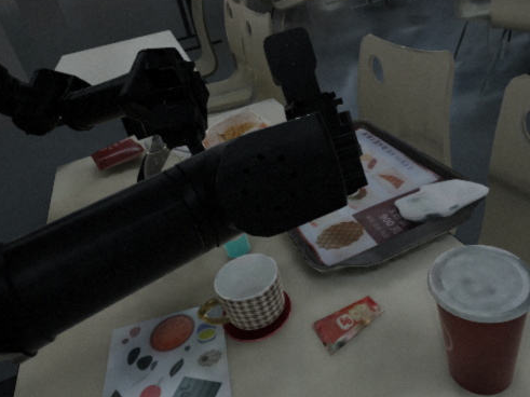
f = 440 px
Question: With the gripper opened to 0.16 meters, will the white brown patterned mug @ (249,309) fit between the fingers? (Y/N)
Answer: Y.

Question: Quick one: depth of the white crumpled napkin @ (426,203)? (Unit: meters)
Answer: The white crumpled napkin @ (426,203) sits about 0.64 meters away.

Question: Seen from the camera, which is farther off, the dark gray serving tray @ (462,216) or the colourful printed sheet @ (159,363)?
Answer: Farther: the dark gray serving tray

